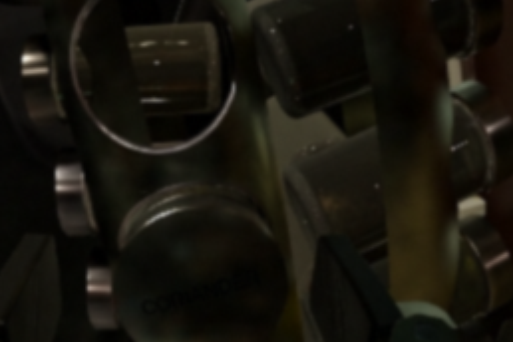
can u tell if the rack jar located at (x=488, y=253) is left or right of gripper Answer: Right
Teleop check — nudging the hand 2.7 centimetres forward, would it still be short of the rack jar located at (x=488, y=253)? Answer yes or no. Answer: Yes
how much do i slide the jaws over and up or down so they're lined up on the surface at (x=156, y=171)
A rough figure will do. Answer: 1 centimetre left and 2 centimetres up
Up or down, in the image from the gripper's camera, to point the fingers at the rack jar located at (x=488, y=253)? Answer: Down
